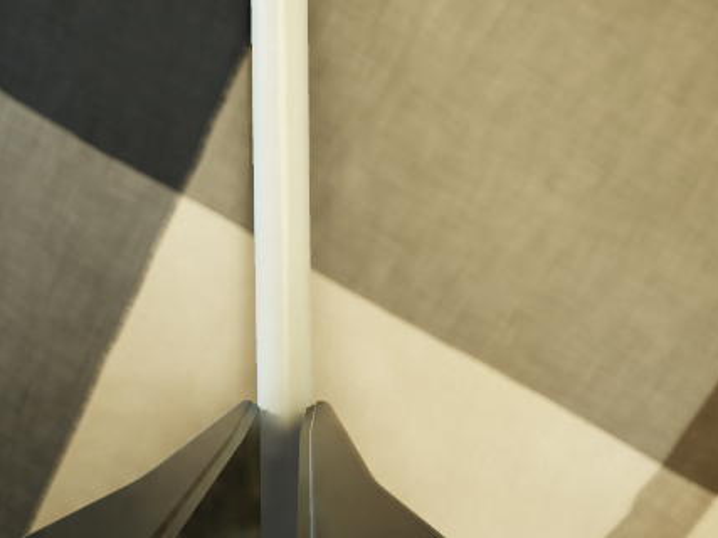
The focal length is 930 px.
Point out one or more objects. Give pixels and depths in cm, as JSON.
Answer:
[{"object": "white hanger", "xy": [281, 358], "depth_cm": 11.2}]

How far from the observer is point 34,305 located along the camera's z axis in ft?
0.432

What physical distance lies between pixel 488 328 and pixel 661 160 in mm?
30

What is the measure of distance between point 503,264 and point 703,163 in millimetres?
27

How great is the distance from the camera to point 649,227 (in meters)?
0.117

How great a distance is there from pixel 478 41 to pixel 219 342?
5.3cm

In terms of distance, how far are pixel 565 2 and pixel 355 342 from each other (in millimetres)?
50

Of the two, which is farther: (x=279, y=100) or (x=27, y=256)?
(x=27, y=256)

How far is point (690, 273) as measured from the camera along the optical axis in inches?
4.64

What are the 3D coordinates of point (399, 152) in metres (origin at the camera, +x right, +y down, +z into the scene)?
(0.005, -0.015, 0.117)

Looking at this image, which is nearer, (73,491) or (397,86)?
(397,86)

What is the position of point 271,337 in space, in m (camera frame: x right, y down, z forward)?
(-0.011, 0.008, 0.112)

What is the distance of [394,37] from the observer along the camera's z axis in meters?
0.115

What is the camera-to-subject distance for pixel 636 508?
127 mm

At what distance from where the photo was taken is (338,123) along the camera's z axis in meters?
0.117

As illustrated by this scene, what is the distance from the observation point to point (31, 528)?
0.144 m

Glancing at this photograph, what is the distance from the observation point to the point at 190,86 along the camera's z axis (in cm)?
11.9
